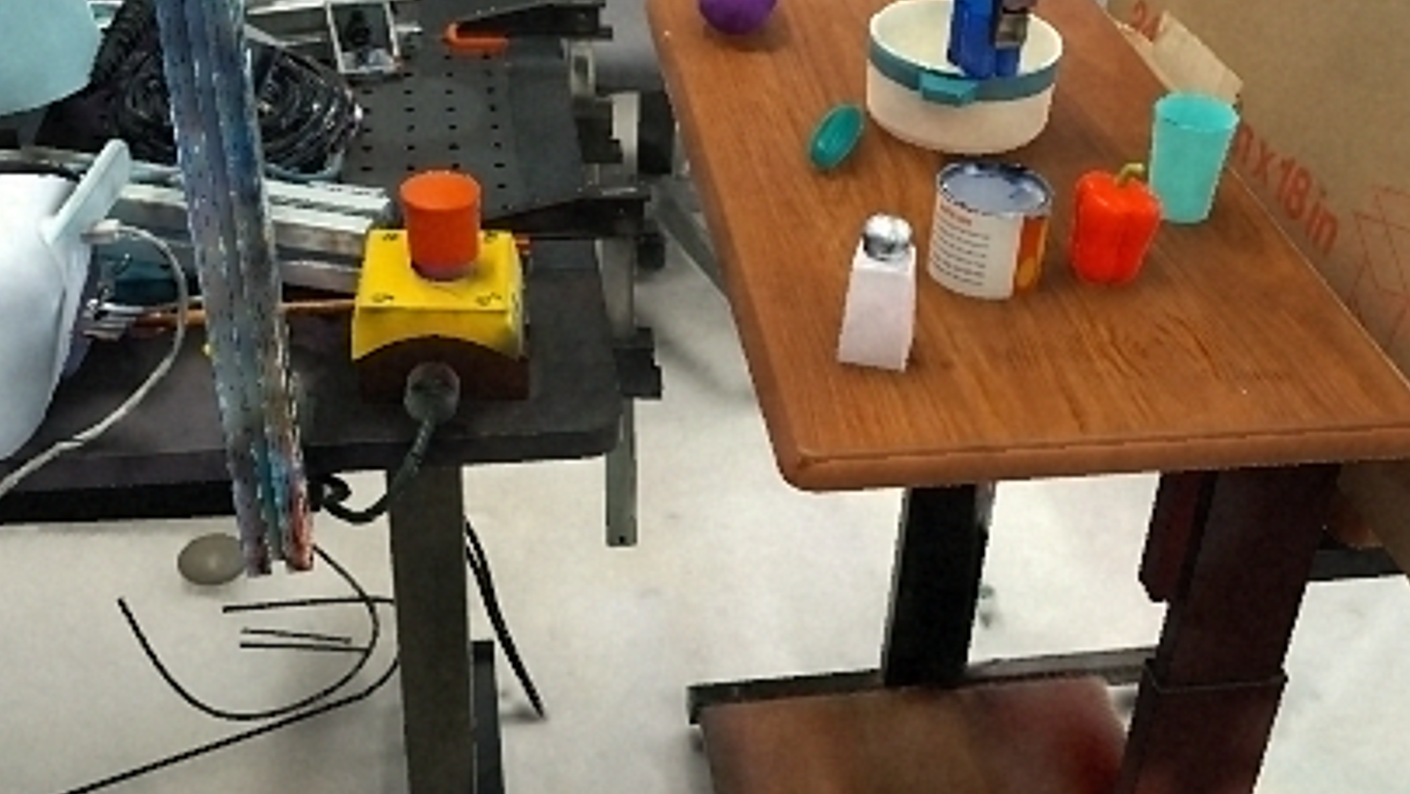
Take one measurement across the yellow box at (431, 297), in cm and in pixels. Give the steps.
Real size ≈ 8.3 cm
Endpoints: (355, 297), (524, 297)
Apparent size = 524 - 355 = 169 px
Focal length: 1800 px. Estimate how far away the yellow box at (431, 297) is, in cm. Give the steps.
Distance = focal length * real size / apparent size = 1800 * 8.3 / 169 = 88.4 cm
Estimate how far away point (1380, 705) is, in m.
1.852
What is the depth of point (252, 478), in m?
0.808
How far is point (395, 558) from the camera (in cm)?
120.9
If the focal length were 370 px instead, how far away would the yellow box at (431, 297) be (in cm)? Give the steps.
Distance = focal length * real size / apparent size = 370 * 8.3 / 169 = 18.2 cm
